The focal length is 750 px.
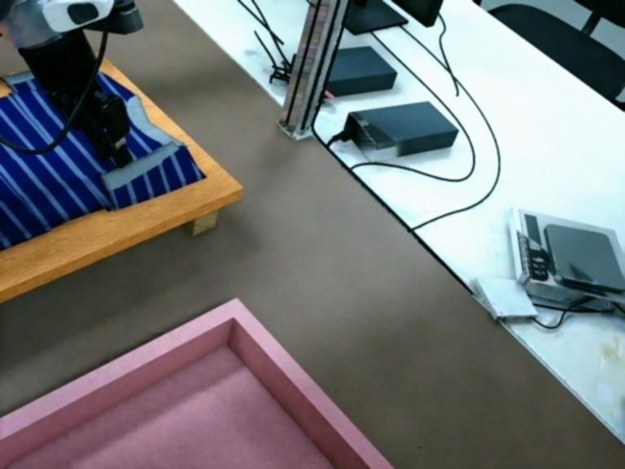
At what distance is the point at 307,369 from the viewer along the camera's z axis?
955 mm

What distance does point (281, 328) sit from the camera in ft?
3.254

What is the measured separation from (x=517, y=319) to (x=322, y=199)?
34.8 cm

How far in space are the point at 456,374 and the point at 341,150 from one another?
46.6cm

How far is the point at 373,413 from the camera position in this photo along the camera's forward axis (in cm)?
93.2

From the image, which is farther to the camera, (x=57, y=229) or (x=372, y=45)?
(x=372, y=45)

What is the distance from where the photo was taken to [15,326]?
0.899 metres

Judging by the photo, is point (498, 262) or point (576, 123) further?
point (576, 123)

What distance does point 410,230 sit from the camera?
1.189m

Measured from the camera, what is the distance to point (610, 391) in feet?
3.459

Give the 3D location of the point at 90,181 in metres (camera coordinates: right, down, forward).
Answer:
(-0.287, -0.069, 0.975)

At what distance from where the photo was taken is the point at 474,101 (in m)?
1.515

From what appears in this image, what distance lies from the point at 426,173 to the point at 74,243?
0.647 meters

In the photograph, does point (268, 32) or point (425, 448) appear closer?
point (425, 448)

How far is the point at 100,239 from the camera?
91.4cm

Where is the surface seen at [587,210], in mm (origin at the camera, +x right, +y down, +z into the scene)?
(491, -43, 1349)

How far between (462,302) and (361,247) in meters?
0.170
